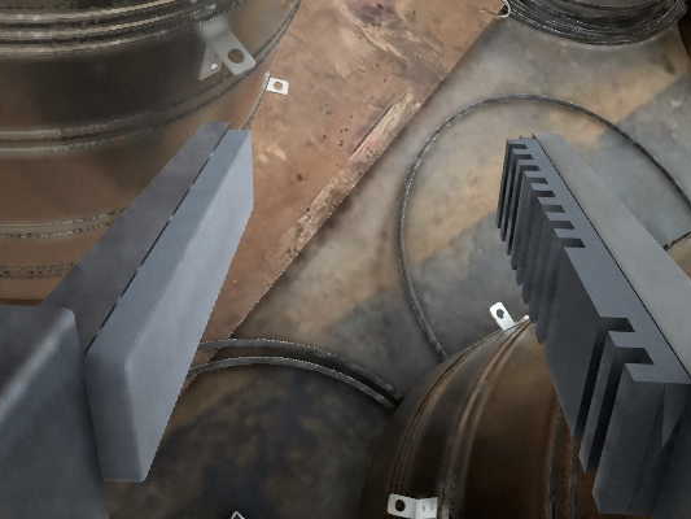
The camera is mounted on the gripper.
How far away does the spot at pixel (572, 453) sit from the point where this was shot? Give it in centimetres. Reply in plain English.
Answer: 37 cm from the camera.
If I drew a straight line from the spot at pixel (541, 450) to the thin dark curved strand @ (402, 213), how long would it be? Give it in centimetres. Reply in plain English.
Answer: It comes to 41 cm.
At what distance from the camera does the thin dark curved strand @ (402, 213) appear? Give it in centimetres. Reply in plain English.
Answer: Looks like 78 cm.
